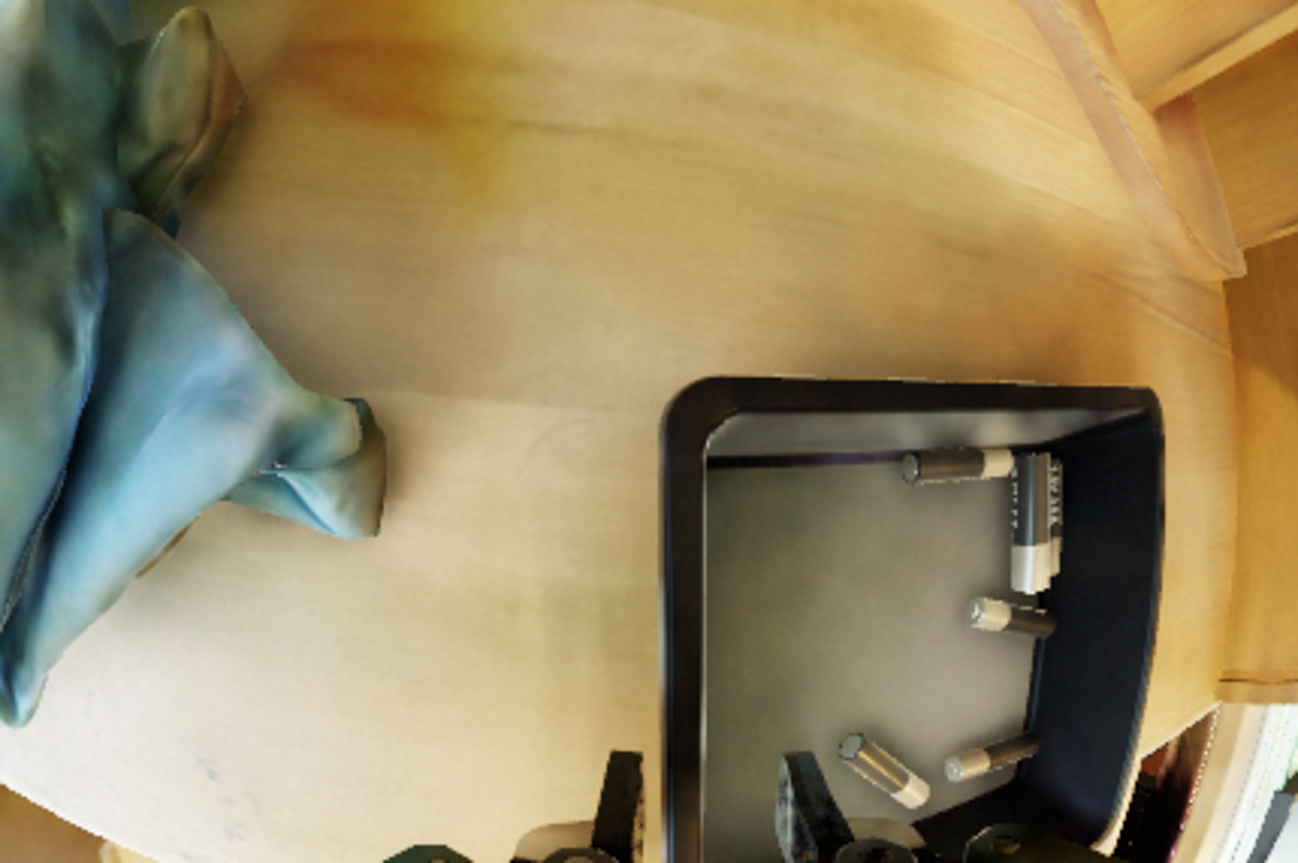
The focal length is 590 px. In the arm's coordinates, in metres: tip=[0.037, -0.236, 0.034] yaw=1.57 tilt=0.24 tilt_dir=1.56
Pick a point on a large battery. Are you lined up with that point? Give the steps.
Large battery: pixel (1033, 547)
Going straight down, the gripper lands at: (697, 766)
Error right in the picture ≈ 0.127 m
Error up in the picture ≈ 0.038 m
Picture right, in the arm's axes = (cos(yaw), sin(yaw)) = (cos(1.57), sin(1.57)) = (0.001, 1.000)
Picture up, in the arm's axes = (-sin(yaw), cos(yaw)) = (-1.000, 0.001)
Move = error right × picture right + error up × picture up = 0.127 × (0.001, 1.000) + 0.038 × (-1.000, 0.001) = (-0.038, 0.127) m
New position = tip + move = (0.037, -0.236) + (-0.038, 0.127) = (-0.001, -0.109) m
Length of the move = √((-0.038)² + 0.127²) = 0.133 m
Lined up (within 0.02 m)? 0.133 ≥ 0.02, so no
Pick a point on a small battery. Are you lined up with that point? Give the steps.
Small battery: pixel (907, 783)
Going straight down, the gripper lands at: (697, 766)
Error right in the picture ≈ 0.079 m
Error up in the picture ≈ -0.039 m
Picture right, in the arm's axes = (cos(yaw), sin(yaw)) = (cos(1.57), sin(1.57)) = (0.001, 1.000)
Picture up, in the arm's axes = (-sin(yaw), cos(yaw)) = (-1.000, 0.001)
Move = error right × picture right + error up × picture up = 0.079 × (0.001, 1.000) + (-0.039) × (-1.000, 0.001) = (0.039, 0.079) m
New position = tip + move = (0.037, -0.236) + (0.039, 0.079) = (0.076, -0.157) m
Length of the move = √(0.039² + 0.079²) = 0.088 m
Lined up (within 0.02 m)? 0.088 ≥ 0.02, so no
